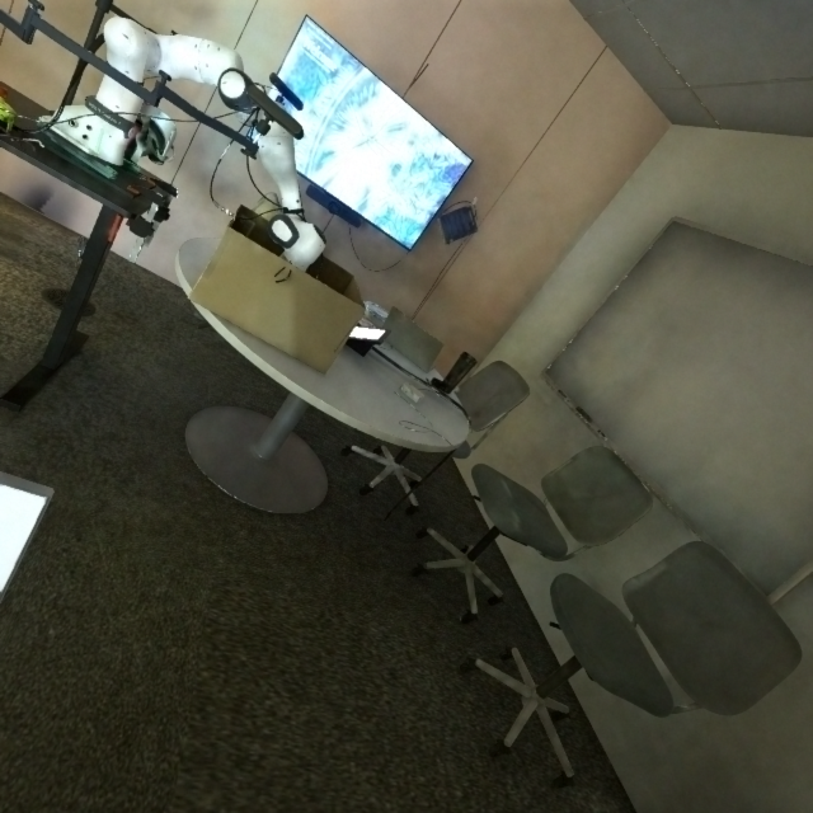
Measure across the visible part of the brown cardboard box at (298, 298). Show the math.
Real span ≈ 45.9 cm
Opposite edges: (214, 251), (354, 329)
Apparent span = √((354 − 214)² + (329 − 251)²) = 160 px
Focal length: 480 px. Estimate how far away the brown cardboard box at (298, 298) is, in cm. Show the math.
Distance from the camera = focal length × real span ÷ apparent span = 480 × 45.9 ÷ 160 = 137.7 cm
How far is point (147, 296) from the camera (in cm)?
287.6
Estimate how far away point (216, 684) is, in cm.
134.9
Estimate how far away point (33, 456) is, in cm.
156.7
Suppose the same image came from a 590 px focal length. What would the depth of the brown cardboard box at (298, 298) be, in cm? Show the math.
Distance from the camera = focal length × real span ÷ apparent span = 590 × 45.9 ÷ 160 = 169.3 cm
